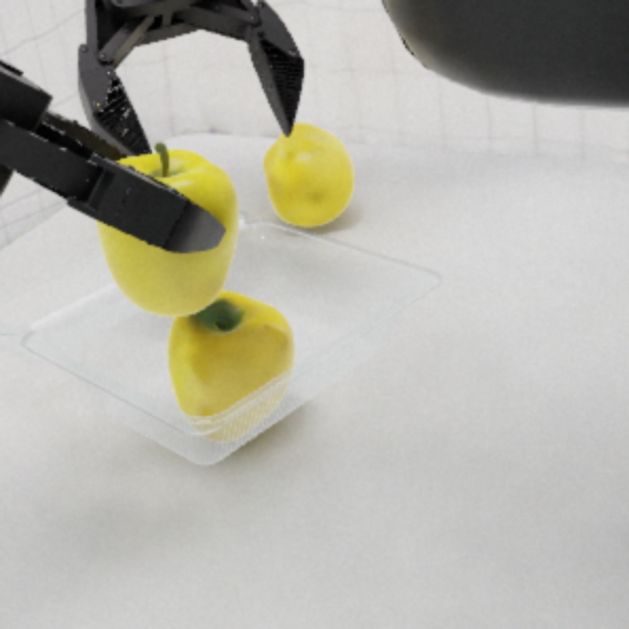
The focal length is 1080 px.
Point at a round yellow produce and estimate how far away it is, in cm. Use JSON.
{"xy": [305, 176], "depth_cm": 88.6}
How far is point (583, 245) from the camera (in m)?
0.848
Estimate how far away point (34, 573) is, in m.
0.570
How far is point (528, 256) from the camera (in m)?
0.840
